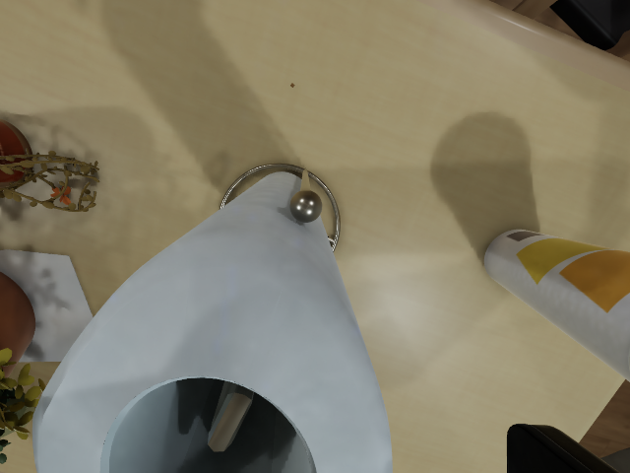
Input: Estimate how far from the lens the paper towel holder at (304,205) is. Reply in plain English.
Output: 88 millimeters, roughly.
Input: how much farther is pixel (410,418) compared to the white cup at (610,303)
Reply in plain English.
Output: It's 194 millimeters deeper.
Input: From the white cup at (610,303), how far is pixel (214,426)? Reply in plain English.
Output: Approximately 255 millimeters.
Input: Is pixel (392,391) more than 600 millimeters from where the picture was taken?
Output: no
Input: how far past pixel (214,426) is pixel (196,41), depth-wise
Reply in plain English.
Output: Depth difference is 226 millimeters.
Input: What's the range from the camera to pixel (11,70)? Reply in plain English.
Output: Estimated at 284 millimeters.
Input: Where along the depth axis is pixel (415,422), counting from the camera? Reply in plain English.
Output: It's 402 millimeters away.
